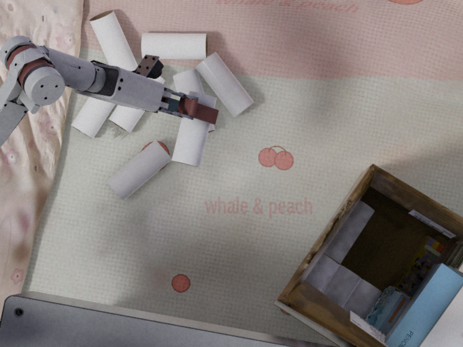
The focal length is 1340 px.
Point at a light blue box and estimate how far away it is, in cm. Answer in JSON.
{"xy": [421, 311], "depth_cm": 200.8}
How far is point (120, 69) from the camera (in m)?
1.72
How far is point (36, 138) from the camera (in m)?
2.08
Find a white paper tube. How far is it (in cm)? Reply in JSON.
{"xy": [184, 145], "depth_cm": 186.6}
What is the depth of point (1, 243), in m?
2.05
